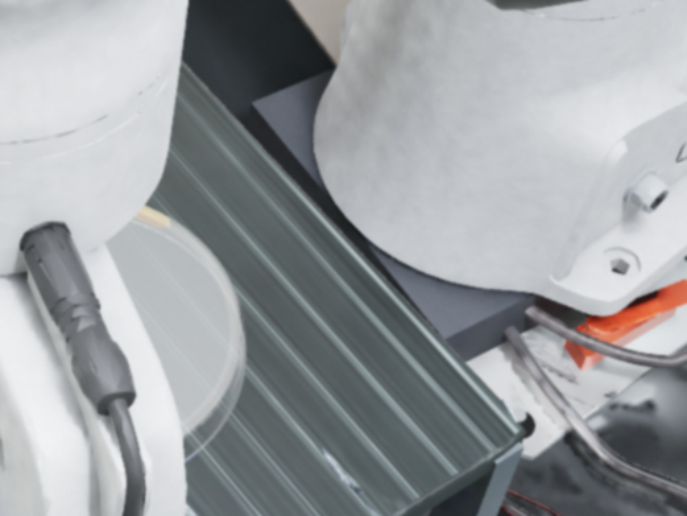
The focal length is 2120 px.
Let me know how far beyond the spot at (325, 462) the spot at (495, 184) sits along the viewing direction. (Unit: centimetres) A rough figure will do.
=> 17 cm
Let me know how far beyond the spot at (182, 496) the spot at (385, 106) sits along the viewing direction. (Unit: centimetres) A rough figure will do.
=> 36 cm
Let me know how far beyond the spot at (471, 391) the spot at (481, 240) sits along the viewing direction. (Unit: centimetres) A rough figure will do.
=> 16 cm
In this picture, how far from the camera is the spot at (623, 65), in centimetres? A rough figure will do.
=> 79 cm
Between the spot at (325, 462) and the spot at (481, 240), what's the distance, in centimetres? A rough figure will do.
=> 21 cm
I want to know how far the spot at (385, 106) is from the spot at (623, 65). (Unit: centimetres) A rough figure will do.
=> 10 cm
